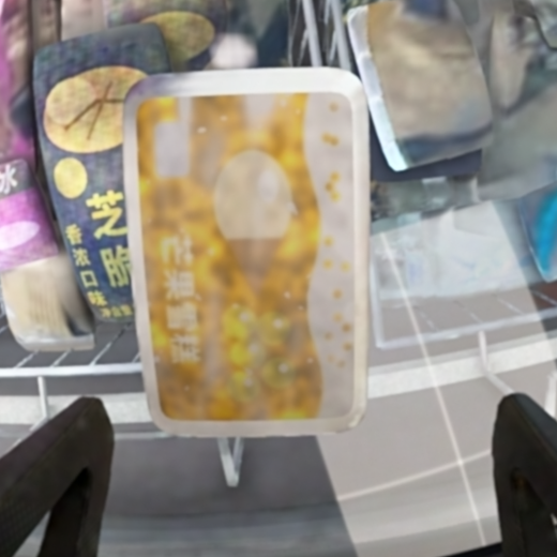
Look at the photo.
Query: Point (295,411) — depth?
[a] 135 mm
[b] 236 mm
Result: a
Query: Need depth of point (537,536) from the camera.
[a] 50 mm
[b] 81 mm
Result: b
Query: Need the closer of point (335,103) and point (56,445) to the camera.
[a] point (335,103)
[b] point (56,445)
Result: b
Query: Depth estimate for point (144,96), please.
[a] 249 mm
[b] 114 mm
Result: b
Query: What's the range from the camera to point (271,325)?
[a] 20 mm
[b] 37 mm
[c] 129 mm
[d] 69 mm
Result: c
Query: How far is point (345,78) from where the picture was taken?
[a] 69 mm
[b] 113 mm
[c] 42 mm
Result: b
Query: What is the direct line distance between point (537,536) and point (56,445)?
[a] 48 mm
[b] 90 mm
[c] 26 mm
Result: b
